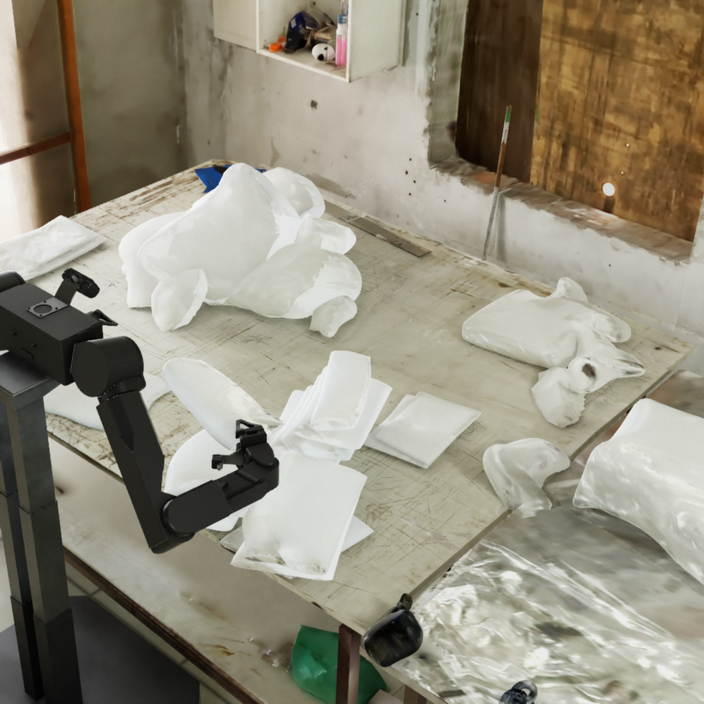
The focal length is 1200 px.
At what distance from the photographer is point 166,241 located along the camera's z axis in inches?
150.91

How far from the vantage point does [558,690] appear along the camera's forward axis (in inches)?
101.85

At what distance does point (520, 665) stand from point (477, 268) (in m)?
1.898

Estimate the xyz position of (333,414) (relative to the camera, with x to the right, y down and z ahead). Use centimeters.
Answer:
(-4.6, 15.8, 304.7)

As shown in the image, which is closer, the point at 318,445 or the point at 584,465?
the point at 318,445

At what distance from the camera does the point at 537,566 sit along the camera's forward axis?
2.933 metres

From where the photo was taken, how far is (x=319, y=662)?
10.732 ft

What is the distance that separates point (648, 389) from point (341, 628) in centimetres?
138.1

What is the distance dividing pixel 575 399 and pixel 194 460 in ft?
3.840

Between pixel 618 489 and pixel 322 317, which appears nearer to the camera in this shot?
pixel 618 489

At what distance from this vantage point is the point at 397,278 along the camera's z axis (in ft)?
13.720

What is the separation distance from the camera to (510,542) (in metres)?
3.001

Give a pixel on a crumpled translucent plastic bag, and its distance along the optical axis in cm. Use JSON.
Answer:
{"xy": [522, 469], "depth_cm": 318.6}

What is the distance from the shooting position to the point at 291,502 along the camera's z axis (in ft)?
9.442

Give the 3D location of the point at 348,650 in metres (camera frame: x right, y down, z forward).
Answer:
(-0.009, 0.700, 2.814)

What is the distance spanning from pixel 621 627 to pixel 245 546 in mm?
889

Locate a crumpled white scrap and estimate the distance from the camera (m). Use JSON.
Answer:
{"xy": [570, 388], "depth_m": 3.572}

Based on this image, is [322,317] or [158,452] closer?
[158,452]

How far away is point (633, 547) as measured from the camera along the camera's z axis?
9.855 feet
